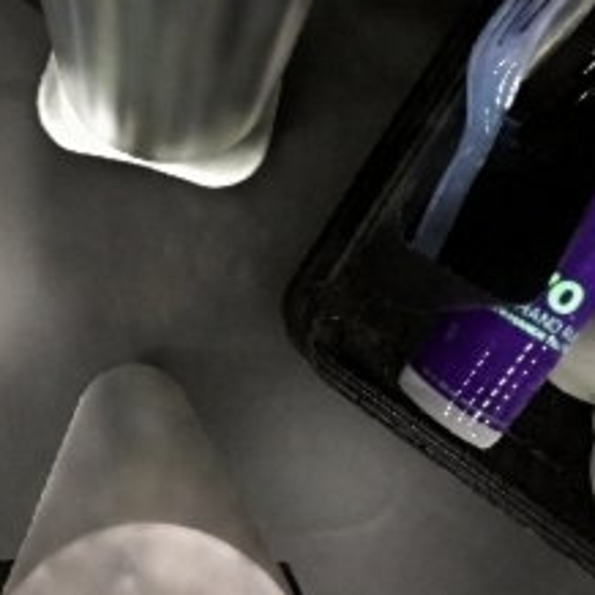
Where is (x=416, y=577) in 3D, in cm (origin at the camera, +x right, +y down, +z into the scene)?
(5.6, 15.0, 38.3)

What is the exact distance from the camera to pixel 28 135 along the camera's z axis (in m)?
0.31

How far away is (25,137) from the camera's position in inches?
12.08

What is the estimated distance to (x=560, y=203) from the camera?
24.3 centimetres

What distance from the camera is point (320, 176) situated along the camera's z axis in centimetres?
36.5

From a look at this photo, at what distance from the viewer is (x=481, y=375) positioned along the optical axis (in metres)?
0.28

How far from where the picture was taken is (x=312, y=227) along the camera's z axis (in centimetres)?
36.4

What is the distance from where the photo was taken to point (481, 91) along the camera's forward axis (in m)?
0.23

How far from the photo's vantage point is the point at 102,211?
1.063 feet

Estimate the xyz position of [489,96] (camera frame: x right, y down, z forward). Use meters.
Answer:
(0.076, -0.087, 0.228)

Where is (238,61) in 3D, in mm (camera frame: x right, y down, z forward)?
(-23, -101, 200)

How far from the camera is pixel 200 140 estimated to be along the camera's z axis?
0.924 feet
